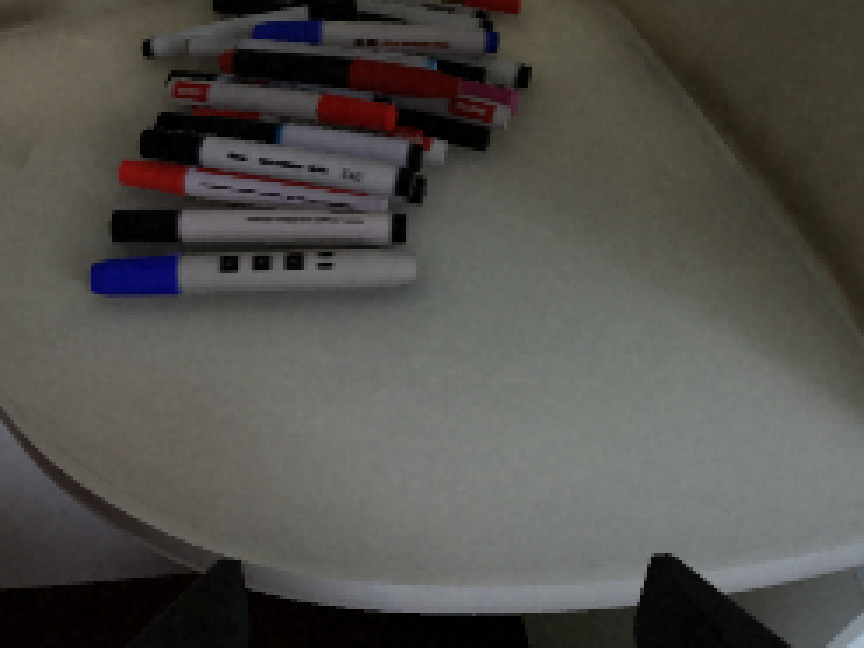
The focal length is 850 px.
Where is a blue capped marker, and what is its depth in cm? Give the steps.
Position in the image: (337, 260)
Edge pixels: (178, 273), (415, 266)
Size in pixels = √((415 - 178)² + (273 - 266)²) = 237 px
Actual size ≈ 10.2 cm
Distance = focal length × actual size / size in pixels = 850 × 10.2 / 237 = 36.6 cm
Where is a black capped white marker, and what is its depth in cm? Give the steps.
Position in the image: (355, 222)
Edge pixels: (179, 227), (404, 227)
Size in pixels = 404 - 179 = 225 px
Actual size ≈ 10.4 cm
Distance = focal length × actual size / size in pixels = 850 × 10.4 / 225 = 39.3 cm
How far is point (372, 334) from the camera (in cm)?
35.4
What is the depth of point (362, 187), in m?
0.39
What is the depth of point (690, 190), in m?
0.42
